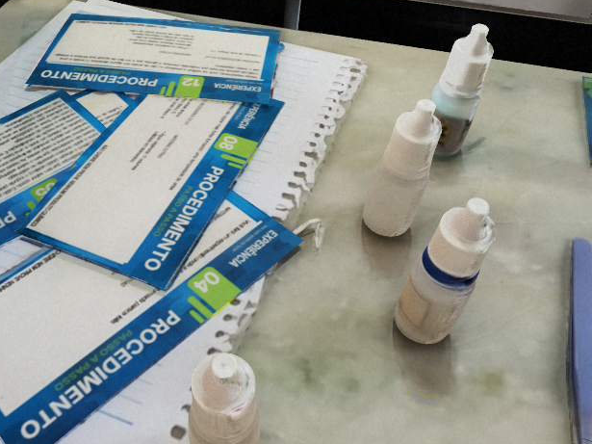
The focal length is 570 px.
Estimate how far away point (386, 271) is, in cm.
24.2
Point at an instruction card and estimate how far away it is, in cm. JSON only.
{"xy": [182, 168], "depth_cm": 27.6}
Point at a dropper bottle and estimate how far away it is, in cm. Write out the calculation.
Location: (425, 323)
Edges: (404, 284), (461, 312)
Apparent size = √((461 − 404)² + (312 − 284)²) = 64 px
True size ≈ 2.2 cm
Distance from the camera = focal length × true size / apparent size = 570 × 2.2 / 64 = 19.6 cm
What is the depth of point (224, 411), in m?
0.144
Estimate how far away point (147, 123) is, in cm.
29.9
